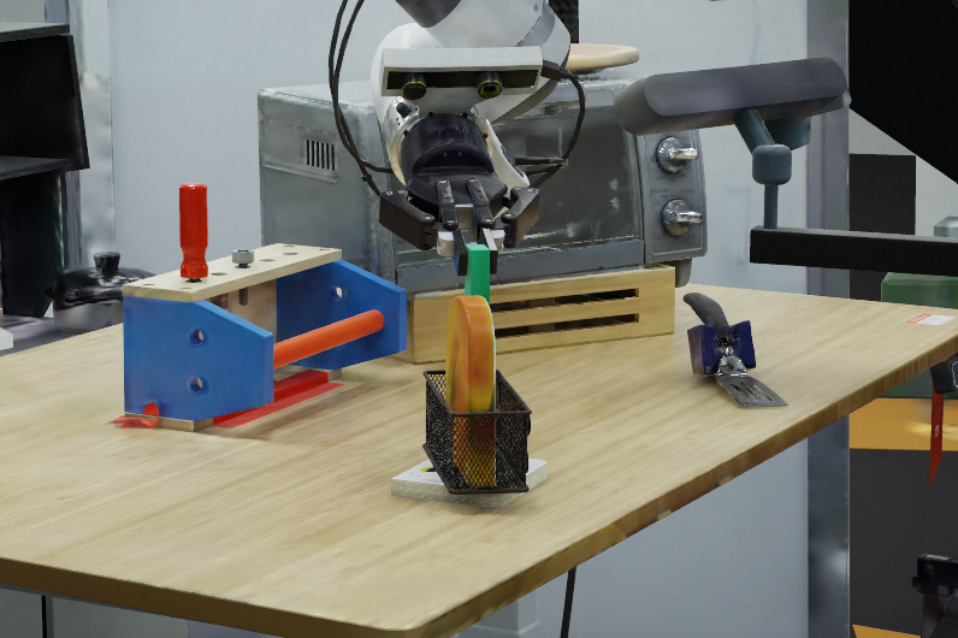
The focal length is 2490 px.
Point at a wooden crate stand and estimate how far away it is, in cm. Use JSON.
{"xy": [637, 311], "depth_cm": 245.6}
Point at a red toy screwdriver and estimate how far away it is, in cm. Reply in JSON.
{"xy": [194, 270], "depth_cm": 210.0}
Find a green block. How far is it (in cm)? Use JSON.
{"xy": [480, 276], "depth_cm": 192.6}
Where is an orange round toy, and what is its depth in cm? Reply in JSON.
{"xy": [465, 318], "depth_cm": 184.3}
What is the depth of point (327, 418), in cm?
213.0
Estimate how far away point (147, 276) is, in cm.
305.1
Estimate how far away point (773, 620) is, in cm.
332.9
